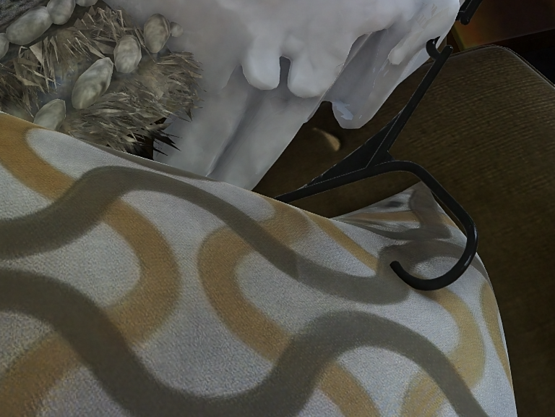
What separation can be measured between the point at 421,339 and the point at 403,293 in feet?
0.121

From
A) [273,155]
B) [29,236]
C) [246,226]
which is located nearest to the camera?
[29,236]

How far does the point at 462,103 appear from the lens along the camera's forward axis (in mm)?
728

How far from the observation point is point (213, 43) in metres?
0.618

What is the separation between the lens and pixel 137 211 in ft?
1.436

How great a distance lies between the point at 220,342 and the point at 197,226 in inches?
2.79

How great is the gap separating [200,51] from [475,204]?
0.233m

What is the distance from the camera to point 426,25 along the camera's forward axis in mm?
616

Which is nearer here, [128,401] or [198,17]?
[128,401]

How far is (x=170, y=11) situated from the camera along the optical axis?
606 mm

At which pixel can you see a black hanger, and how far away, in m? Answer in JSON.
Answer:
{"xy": [379, 146], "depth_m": 0.588}

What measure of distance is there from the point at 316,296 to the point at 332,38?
0.764 ft

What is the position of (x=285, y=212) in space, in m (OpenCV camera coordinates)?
(0.004, 0.002, 0.514)

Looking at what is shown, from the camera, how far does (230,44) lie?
2.015ft

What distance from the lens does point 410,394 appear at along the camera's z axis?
1.456ft

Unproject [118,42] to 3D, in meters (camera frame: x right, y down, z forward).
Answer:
(-0.108, -0.113, 0.603)

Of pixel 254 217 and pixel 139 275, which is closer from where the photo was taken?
pixel 139 275

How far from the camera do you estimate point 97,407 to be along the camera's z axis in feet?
1.200
